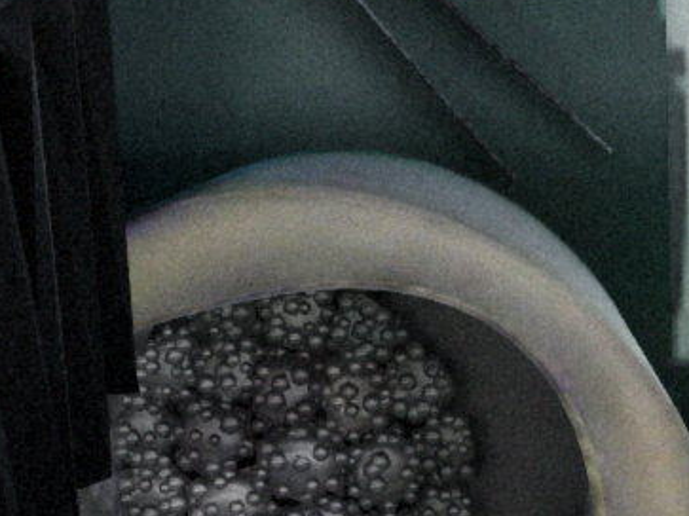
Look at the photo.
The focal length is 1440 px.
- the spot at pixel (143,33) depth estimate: 232 millimeters.
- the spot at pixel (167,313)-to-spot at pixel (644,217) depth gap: 48 millimeters.
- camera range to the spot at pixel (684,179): 229 millimeters.
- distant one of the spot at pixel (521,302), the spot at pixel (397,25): The spot at pixel (397,25).
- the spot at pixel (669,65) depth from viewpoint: 226 millimeters.
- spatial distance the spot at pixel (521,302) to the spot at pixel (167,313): 44 millimeters.
